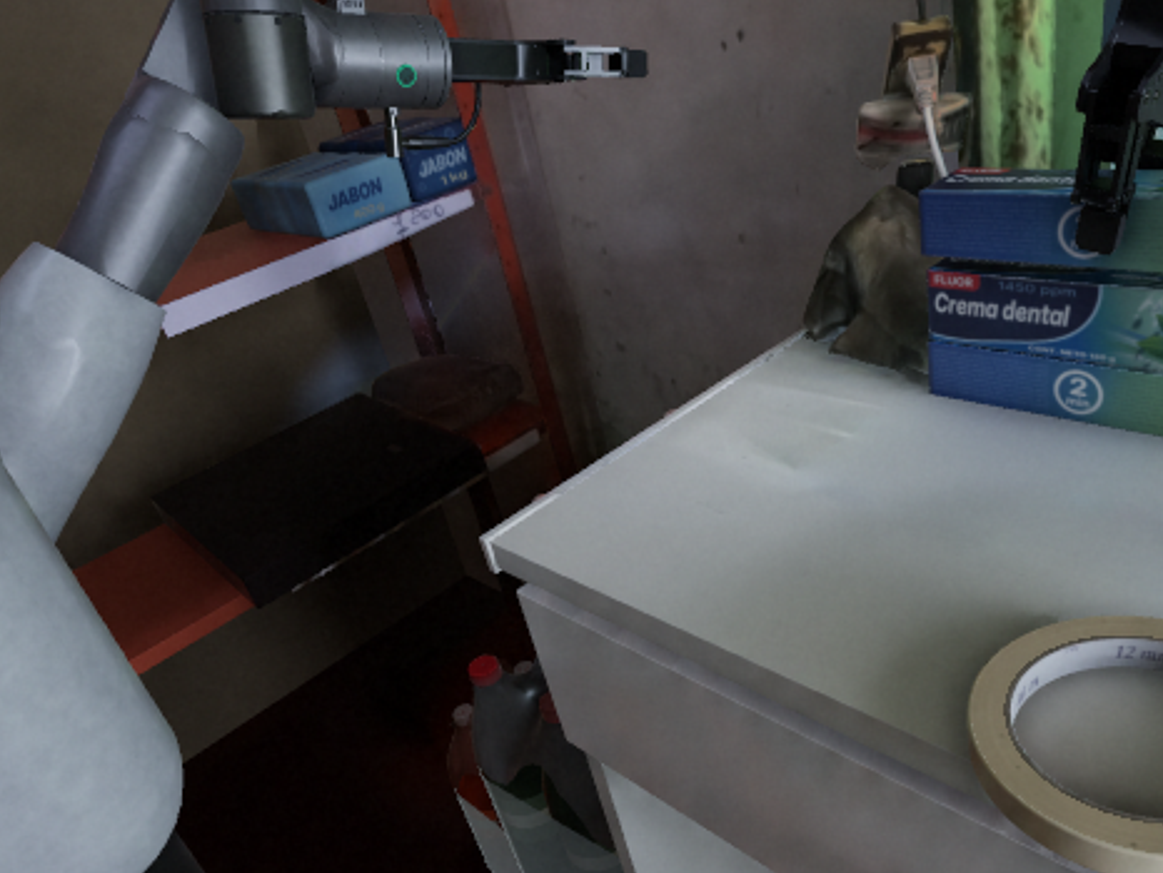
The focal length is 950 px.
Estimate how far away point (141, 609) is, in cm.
116.7
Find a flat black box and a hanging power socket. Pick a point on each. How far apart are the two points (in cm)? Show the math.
Flat black box: at (253, 530), depth ≈ 118.6 cm
Hanging power socket: at (902, 118), depth ≈ 77.9 cm
Offset in the image plane ≈ 77.4 cm
Depth offset = 118.6 - 77.9 = 40.7 cm
Total distance = √(offset in the image plane² + depth offset²) = √(77.4² + 40.7²) = 87.4 cm
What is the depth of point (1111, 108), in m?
0.386
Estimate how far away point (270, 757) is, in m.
1.811
